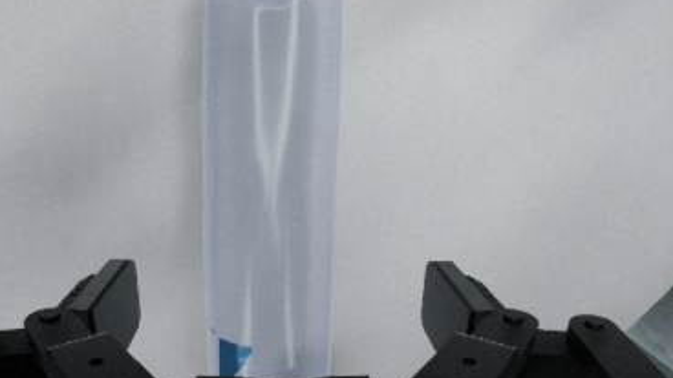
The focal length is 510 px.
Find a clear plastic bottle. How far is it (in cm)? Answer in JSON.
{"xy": [293, 61], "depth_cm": 19.8}
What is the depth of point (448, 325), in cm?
12.5
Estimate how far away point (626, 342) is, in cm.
9.0
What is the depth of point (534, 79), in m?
0.267
